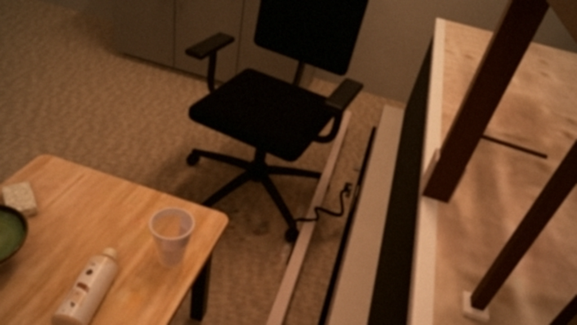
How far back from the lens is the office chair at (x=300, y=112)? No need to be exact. 6 feet
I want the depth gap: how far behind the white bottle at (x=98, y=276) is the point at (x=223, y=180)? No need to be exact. 4 feet
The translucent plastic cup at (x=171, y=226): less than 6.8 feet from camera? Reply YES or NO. YES
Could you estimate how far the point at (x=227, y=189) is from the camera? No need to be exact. 6 feet
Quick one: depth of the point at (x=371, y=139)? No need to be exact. 8 feet
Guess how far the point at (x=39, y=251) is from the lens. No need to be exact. 4 feet
